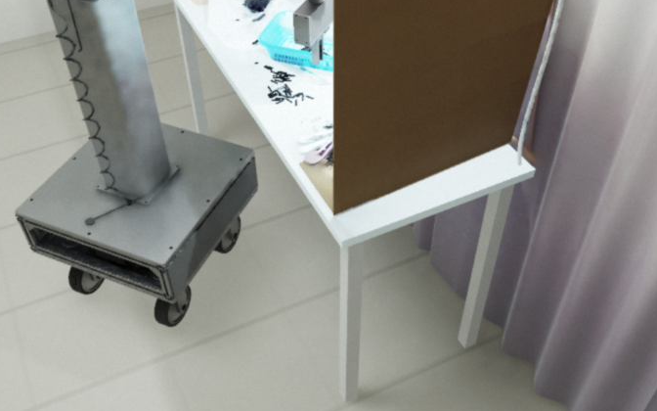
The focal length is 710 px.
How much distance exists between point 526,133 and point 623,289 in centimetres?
43.3

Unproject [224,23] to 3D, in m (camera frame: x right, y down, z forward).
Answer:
(-0.314, -0.547, 2.142)

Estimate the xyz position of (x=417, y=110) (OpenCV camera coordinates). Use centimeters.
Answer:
(18.9, -20.1, 149.7)

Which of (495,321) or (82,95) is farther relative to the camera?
(495,321)

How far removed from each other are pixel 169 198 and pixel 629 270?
1.264m

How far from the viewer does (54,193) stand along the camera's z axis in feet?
6.928

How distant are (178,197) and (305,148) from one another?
551 mm

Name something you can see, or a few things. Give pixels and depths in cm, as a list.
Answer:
- cardboard sheet (409, 43): 136.5 cm

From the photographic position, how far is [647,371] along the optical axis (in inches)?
64.88

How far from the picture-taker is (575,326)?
1798mm

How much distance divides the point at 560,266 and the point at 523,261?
16.1 centimetres

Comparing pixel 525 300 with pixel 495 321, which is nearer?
pixel 525 300

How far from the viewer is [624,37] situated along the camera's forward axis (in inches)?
53.64

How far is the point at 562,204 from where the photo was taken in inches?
66.40

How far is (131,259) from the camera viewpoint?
196.4 cm

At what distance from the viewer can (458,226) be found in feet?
7.078

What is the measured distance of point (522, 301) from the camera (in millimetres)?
1972

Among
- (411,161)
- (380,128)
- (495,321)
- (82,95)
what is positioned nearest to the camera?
(380,128)
